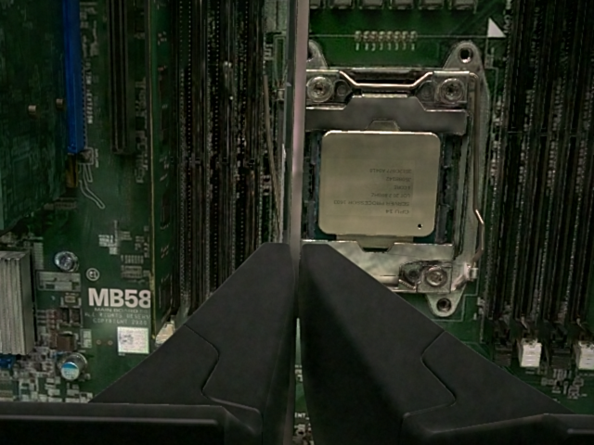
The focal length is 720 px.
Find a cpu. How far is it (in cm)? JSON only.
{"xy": [374, 184], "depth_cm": 26.2}
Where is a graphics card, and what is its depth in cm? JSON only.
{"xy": [1, 72], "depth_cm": 20.5}
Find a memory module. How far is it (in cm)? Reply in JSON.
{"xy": [160, 187], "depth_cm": 25.5}
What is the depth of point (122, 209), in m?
0.28
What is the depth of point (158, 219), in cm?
25.4
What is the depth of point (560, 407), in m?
0.06
